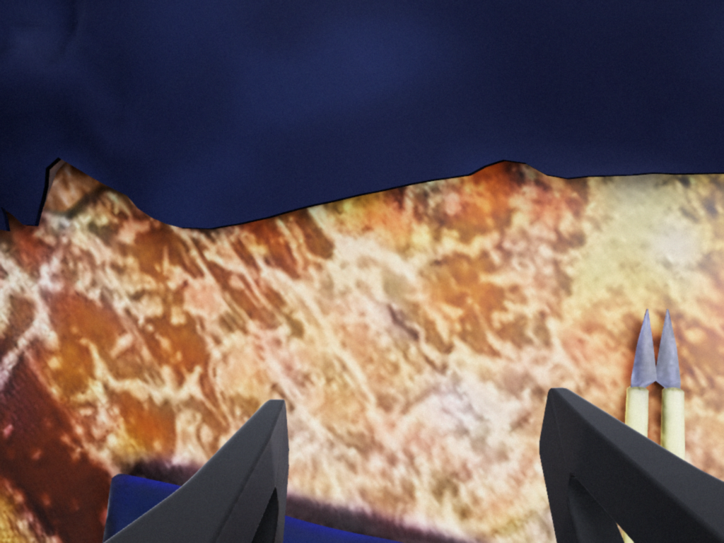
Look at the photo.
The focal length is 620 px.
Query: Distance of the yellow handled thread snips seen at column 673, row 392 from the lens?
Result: 23.1 centimeters
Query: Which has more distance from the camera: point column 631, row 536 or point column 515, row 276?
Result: point column 515, row 276
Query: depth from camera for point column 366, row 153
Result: 21.3 centimeters
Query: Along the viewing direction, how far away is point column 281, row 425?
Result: 10.1 centimeters
